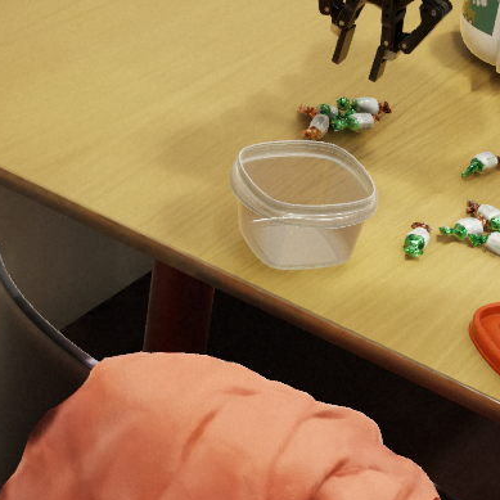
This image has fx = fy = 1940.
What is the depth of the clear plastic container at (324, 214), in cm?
167.7
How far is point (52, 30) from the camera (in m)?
1.971
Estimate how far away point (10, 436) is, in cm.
154.7
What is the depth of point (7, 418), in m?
1.548
